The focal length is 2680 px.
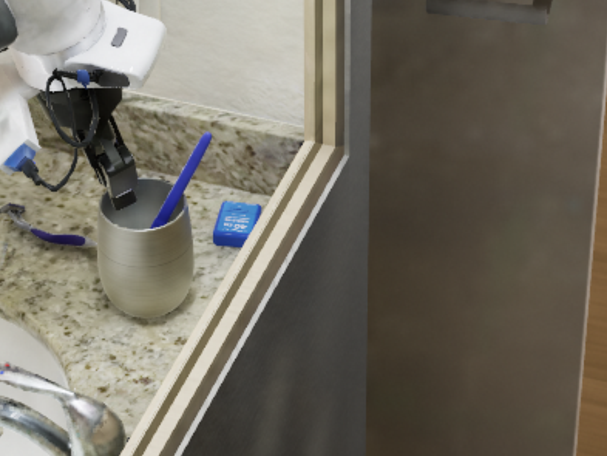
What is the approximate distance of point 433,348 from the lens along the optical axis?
2950 millimetres

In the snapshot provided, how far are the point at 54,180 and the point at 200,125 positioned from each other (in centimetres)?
15.8

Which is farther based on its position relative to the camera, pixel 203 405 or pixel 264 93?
pixel 264 93

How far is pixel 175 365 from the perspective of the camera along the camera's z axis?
2165 millimetres

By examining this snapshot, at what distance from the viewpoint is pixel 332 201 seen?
2.43 metres

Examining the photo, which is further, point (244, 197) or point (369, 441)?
point (369, 441)

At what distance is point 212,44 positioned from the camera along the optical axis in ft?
8.22

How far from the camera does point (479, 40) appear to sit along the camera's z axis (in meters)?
2.69

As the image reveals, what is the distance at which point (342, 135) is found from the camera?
243.1cm

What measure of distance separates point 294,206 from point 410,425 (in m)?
0.73

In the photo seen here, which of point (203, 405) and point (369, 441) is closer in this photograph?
point (203, 405)

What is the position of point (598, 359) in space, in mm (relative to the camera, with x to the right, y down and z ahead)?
(399, 178, 3635)

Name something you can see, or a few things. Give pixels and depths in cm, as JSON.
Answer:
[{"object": "toothbrush", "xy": [158, 223], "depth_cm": 239.8}, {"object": "faucet", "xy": [94, 453], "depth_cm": 217.9}]

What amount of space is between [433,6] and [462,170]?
240 mm

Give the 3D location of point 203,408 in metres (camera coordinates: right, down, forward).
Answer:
(-0.082, 0.148, 2.184)

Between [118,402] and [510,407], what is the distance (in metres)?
0.75

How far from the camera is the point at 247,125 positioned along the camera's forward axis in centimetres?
252.9

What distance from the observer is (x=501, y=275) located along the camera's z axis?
2868 mm
